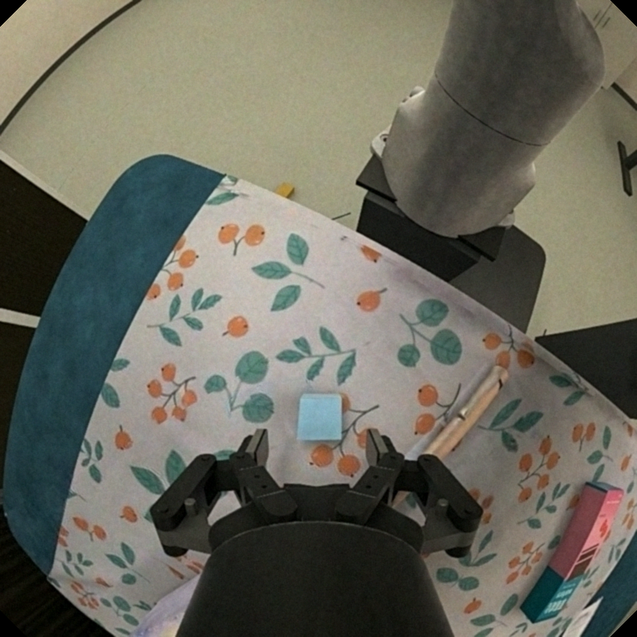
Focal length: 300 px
- Which one is deeper in the image, the light blue cube block at (x=323, y=415) or pixel (x=522, y=85)? Tell me briefly.
- The light blue cube block at (x=323, y=415), I'd say.
- depth of the wooden rolling pin at (x=443, y=440)
(Unit: inches) Tell me briefly.
- Approximately 9.3 inches.
- Give the 3D distance separating the light blue cube block at (x=323, y=415) and the wooden rolling pin at (x=443, y=440). (Unit: inches) Tell me briefly.
- 4.5 inches or so.
- Using depth, how far is pixel (x=476, y=255) from pixel (x=507, y=318)? (Unit: inches) Tell me briefly.
- They're about 27.8 inches apart.
- closer to camera: pixel (x=476, y=255) or pixel (x=378, y=477)? Tell me briefly.
- Pixel (x=378, y=477), it seems.
- In this picture, how far from the camera is pixel (x=510, y=232)? (Unit: inches) Tell me briefly.
- Estimated at 34.4 inches.
- How far is pixel (x=378, y=477) located from pixel (x=482, y=173)? (Unit: inches) Tell me briefly.
- Looks like 8.8 inches.
